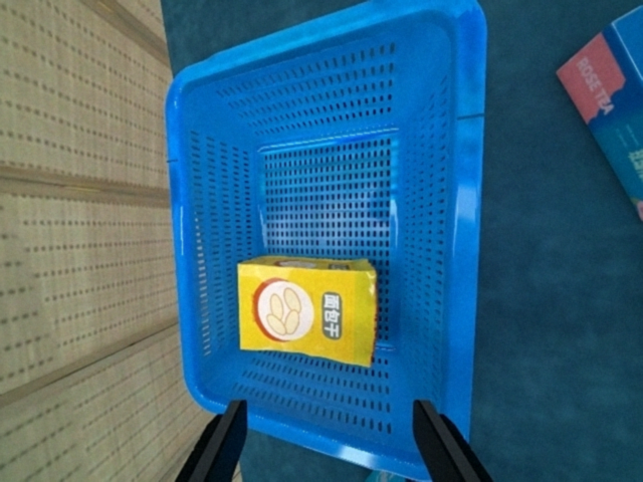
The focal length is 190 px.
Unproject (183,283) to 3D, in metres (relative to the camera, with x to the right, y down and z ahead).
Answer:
(-0.144, 0.044, 0.203)

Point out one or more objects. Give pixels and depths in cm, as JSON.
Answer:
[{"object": "blue basket", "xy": [446, 41], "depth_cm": 12.9}]

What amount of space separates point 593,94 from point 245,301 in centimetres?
37.6

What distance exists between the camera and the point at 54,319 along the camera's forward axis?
0.51 meters

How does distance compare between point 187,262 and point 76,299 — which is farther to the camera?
point 76,299

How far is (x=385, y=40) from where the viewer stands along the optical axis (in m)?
0.14

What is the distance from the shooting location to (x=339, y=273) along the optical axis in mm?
197

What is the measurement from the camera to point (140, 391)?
67.4 centimetres

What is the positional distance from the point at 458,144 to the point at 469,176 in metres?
0.02

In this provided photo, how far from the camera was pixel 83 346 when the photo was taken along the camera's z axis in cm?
55.8

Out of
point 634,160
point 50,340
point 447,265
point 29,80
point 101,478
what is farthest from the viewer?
point 101,478

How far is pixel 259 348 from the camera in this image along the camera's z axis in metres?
0.23

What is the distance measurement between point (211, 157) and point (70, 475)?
946 millimetres

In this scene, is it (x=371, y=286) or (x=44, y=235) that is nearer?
(x=371, y=286)

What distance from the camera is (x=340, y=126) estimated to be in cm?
23.2

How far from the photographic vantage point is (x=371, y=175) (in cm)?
23.5

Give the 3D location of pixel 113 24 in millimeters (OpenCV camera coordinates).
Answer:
(-611, -635, 571)

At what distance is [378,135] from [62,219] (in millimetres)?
811
